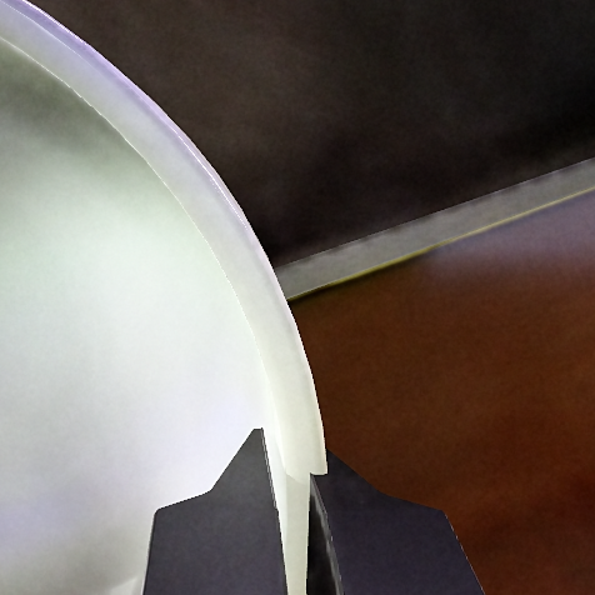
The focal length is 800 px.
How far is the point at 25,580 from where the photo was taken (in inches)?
6.31

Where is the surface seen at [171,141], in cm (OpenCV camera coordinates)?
(-1.3, -1.6, 8.2)

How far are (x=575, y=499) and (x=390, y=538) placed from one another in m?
0.184

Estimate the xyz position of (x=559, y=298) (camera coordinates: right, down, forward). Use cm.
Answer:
(9.4, 0.0, 29.7)

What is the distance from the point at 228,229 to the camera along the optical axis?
0.277 ft

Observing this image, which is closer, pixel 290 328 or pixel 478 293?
pixel 290 328

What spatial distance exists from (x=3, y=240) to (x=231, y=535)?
97 mm

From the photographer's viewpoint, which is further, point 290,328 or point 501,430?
point 501,430

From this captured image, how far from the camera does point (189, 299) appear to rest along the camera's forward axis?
13.8 cm

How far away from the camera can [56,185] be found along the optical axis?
13.9cm

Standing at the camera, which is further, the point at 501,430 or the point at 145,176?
the point at 501,430

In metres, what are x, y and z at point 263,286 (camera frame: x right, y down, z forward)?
(-0.004, -0.001, 0.086)

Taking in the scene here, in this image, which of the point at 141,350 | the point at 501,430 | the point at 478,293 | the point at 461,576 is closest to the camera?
the point at 461,576

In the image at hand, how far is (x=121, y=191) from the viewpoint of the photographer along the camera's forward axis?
0.438 feet

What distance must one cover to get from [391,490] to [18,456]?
131 millimetres

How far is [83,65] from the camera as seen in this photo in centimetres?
8.1

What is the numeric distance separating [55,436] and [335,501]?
0.314ft

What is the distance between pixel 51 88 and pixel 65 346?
57 mm

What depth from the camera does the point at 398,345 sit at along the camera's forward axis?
29.9 cm

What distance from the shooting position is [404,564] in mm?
72

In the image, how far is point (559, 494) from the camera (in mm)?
244

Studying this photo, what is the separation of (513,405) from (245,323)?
170 millimetres

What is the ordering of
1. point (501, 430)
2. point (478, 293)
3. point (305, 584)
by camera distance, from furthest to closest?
1. point (478, 293)
2. point (501, 430)
3. point (305, 584)
